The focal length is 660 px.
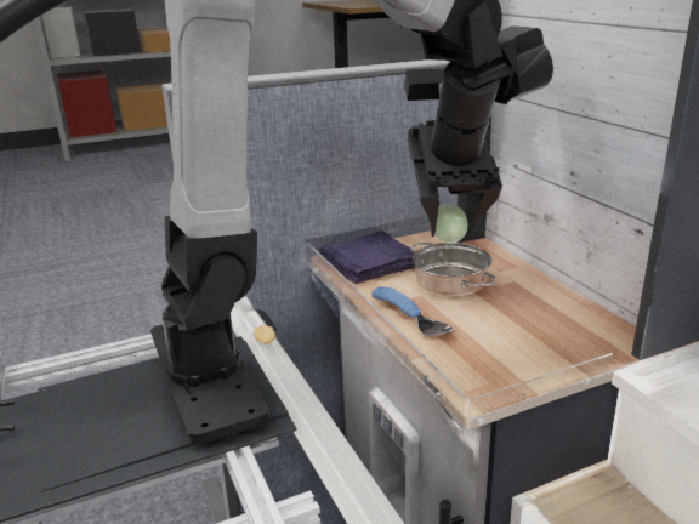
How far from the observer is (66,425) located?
0.58 meters

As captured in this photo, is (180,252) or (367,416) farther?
(367,416)

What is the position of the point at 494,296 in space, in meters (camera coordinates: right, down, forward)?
(0.174, 0.041, 0.782)

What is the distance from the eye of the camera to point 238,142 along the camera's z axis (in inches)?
21.59

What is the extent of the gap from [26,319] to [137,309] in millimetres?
328

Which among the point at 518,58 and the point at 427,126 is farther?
the point at 427,126

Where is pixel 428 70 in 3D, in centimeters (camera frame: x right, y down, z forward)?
(9.3, -22.4, 76.9)

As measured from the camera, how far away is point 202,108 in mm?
524

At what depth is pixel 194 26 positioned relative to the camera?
495mm

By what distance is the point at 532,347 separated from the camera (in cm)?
67.7

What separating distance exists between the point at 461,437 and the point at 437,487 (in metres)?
0.11

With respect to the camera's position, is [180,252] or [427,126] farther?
[427,126]

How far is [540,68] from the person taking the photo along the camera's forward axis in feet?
2.22

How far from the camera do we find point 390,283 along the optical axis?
0.82 metres

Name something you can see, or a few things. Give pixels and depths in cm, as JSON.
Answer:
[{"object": "blue handled spoon", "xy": [408, 308], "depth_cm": 73.5}, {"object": "silver metal pot", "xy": [459, 268], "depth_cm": 85.2}]

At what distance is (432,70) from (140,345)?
1.508 feet

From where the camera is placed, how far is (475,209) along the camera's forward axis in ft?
2.52

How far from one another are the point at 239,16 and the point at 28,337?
170.2cm
